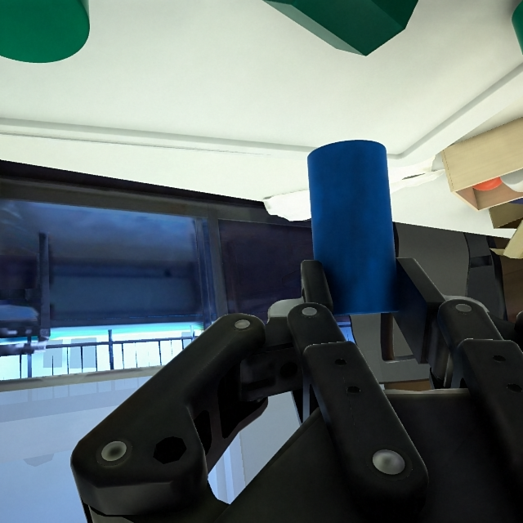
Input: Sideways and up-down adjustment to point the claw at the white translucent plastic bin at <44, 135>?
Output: Left 15.6 cm / up 4.0 cm.
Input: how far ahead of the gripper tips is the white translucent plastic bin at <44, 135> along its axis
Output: About 9.9 cm.
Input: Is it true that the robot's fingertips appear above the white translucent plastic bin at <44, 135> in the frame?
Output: No.
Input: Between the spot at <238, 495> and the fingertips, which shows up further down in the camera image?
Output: The spot at <238, 495>.
